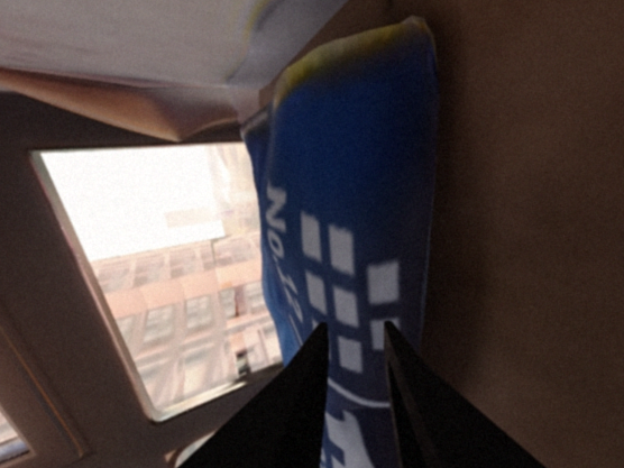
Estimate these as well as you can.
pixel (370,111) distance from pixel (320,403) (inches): 4.3
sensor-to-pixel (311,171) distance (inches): 4.8
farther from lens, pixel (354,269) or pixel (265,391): pixel (354,269)
